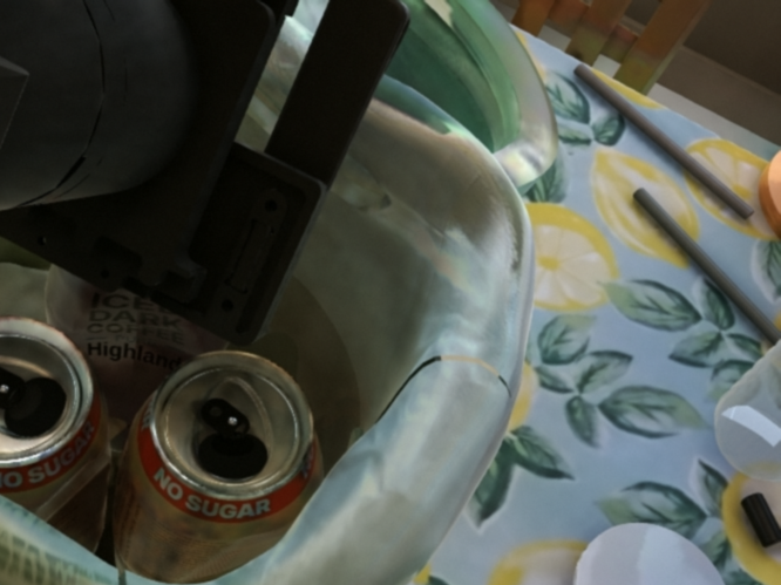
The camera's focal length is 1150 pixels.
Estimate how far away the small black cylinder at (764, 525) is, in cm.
53.5
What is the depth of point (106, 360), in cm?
44.0
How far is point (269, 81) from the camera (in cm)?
37.9
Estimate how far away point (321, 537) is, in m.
0.292
